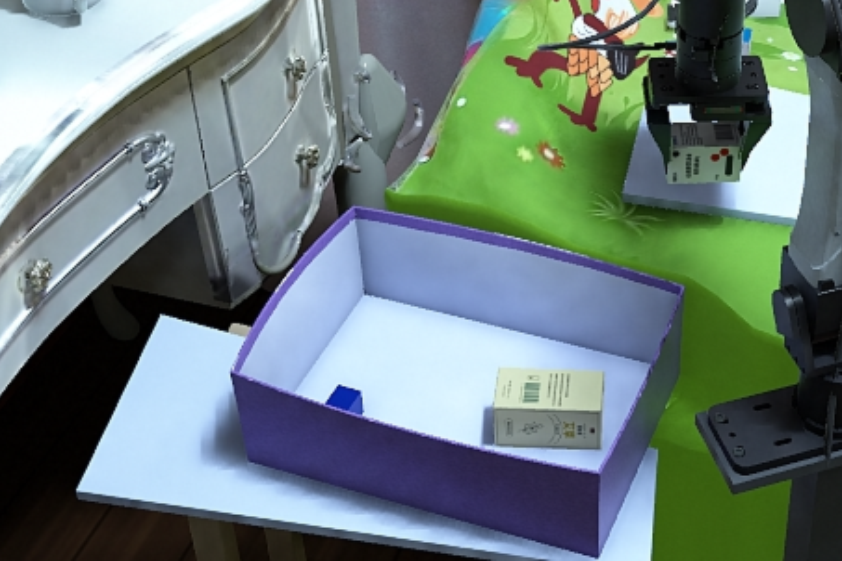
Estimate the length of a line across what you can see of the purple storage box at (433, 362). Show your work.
Actual span ~ 36.5 cm
Edge pixels: (258, 314), (657, 425)
Apparent span = sqrt((657 - 258)**2 + (425 - 314)**2) = 414 px
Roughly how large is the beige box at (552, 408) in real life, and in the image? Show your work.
Actual span ~ 9.6 cm
Edge pixels: (492, 408), (603, 408)
Apparent span = 603 - 492 = 111 px
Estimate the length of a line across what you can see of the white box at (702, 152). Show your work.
Actual span ~ 6.0 cm
Edge pixels: (671, 153), (737, 151)
Apparent span = sqrt((737 - 671)**2 + (153 - 151)**2) = 66 px
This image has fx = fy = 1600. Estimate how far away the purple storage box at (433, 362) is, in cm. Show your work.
Depth = focal length * actual span / apparent span = 1600 * 36.5 / 414 = 141.1 cm
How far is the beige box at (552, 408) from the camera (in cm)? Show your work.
Depth = focal length * actual span / apparent span = 1600 * 9.6 / 111 = 138.4 cm
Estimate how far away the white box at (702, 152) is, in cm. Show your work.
Depth = focal length * actual span / apparent span = 1600 * 6.0 / 66 = 145.5 cm
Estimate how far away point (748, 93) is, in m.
1.384
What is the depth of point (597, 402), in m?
1.388
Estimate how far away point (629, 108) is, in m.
1.645
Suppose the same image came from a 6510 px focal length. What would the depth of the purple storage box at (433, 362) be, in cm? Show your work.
Depth = focal length * actual span / apparent span = 6510 * 36.5 / 414 = 573.9 cm
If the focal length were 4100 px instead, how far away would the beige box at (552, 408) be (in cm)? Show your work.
Depth = focal length * actual span / apparent span = 4100 * 9.6 / 111 = 354.6 cm
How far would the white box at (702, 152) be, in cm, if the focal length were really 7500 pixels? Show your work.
Depth = focal length * actual span / apparent span = 7500 * 6.0 / 66 = 681.8 cm
